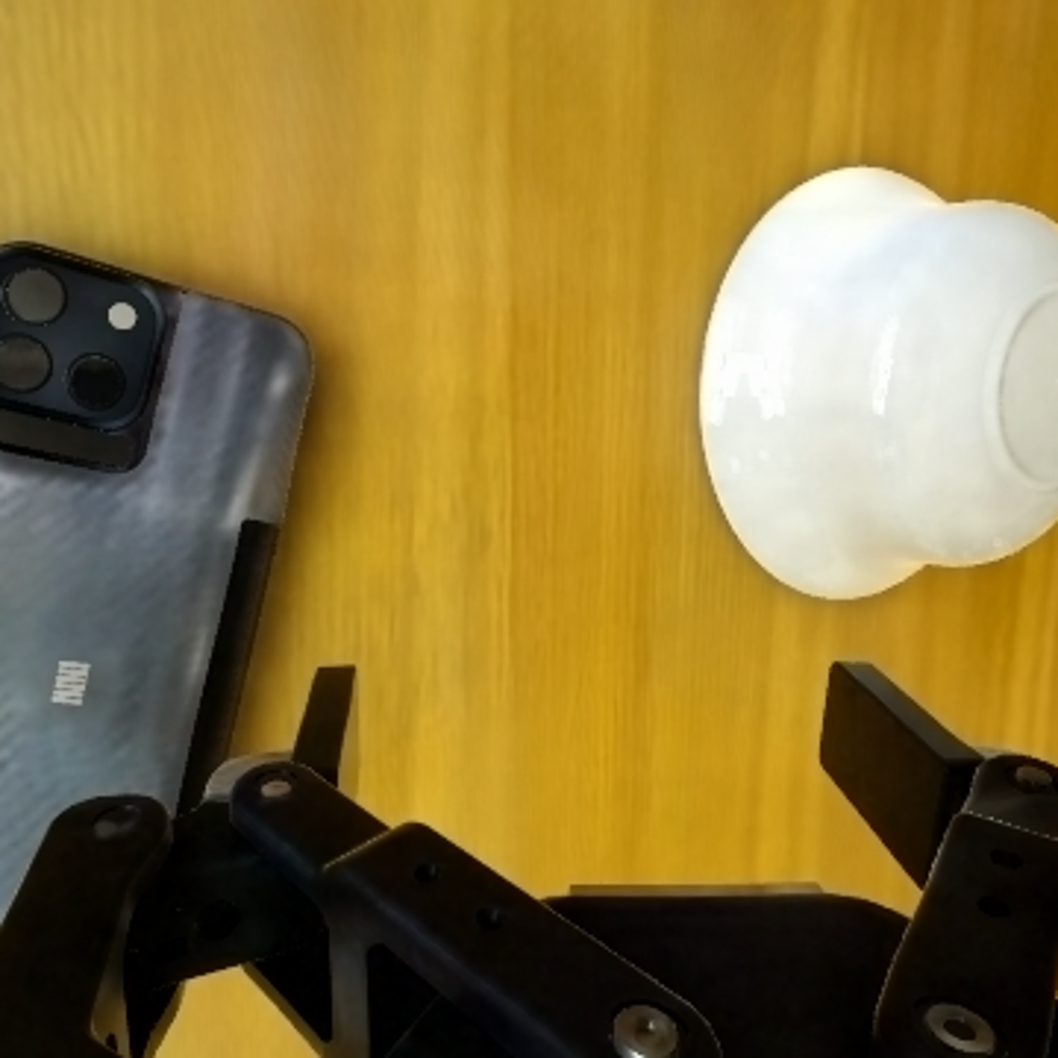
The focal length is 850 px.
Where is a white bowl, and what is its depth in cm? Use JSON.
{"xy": [965, 395], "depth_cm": 23.1}
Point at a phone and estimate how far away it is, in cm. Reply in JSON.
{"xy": [66, 559], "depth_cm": 18.4}
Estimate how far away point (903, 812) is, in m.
0.13
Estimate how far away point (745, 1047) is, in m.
0.07
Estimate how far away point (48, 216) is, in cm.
18.5
